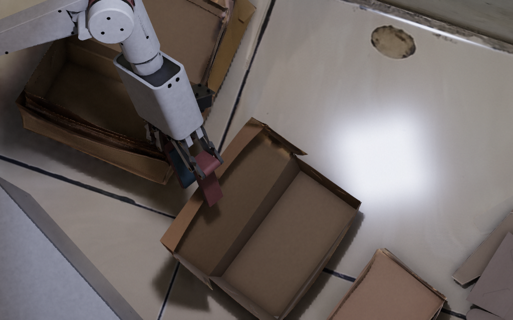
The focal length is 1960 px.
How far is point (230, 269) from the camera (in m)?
2.344
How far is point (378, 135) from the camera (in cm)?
234.9
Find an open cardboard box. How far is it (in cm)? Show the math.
Position in the image: (284, 228)
Edges: (218, 285), (307, 164)
Apparent size = sqrt((307 - 218)**2 + (285 - 164)**2) = 150 px
Actual size ~ 17.9 cm
Distance = focal length * actual size / apparent size = 1960 * 17.9 / 150 = 233.9 cm
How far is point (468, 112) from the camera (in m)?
2.341
